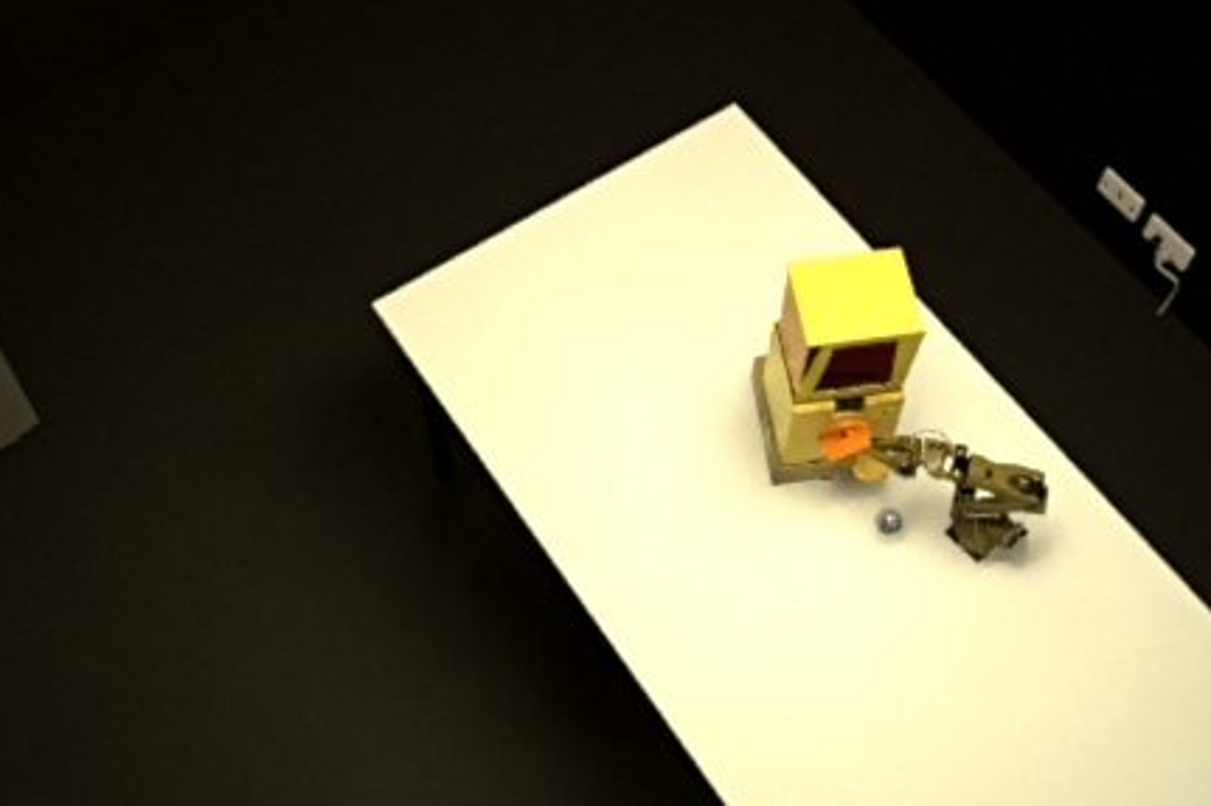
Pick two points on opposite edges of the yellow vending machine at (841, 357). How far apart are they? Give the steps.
Physical size ~ 25.1 cm
Endpoints: (770, 344), (910, 370)
Size in pixels = sqrt((910 - 770)**2 + (370 - 344)**2) = 142 px
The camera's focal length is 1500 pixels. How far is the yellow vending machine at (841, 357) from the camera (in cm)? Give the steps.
Depth = focal length * physical size / size in pixels = 1500 * 25.1 / 142 = 265.1 cm
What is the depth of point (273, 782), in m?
3.220
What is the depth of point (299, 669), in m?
3.349
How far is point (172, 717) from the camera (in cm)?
329.6
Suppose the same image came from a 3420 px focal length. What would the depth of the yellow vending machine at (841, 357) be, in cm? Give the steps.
Depth = focal length * physical size / size in pixels = 3420 * 25.1 / 142 = 604.5 cm
